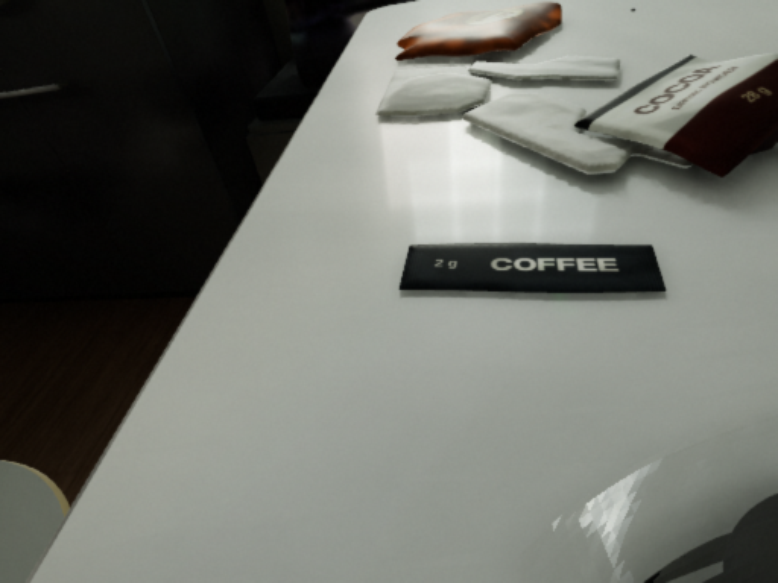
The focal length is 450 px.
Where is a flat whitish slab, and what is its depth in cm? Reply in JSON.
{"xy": [464, 96], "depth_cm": 35.0}
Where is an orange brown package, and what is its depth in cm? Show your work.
Position in the image: (506, 31)
Edge pixels: (396, 42), (562, 22)
Size in the image = √((562 - 396)² + (42 - 22)²) = 167 px
True size ≈ 18.0 cm
Depth = focal length × true size / size in the image = 450 × 18.0 / 167 = 48.5 cm
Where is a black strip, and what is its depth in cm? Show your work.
Position in the image: (421, 264)
Edge pixels: (404, 267), (659, 267)
Size in the image = 659 - 404 = 255 px
True size ≈ 10.6 cm
Depth = focal length × true size / size in the image = 450 × 10.6 / 255 = 18.7 cm
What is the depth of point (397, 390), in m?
0.159
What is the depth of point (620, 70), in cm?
36.7
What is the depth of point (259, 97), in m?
1.167
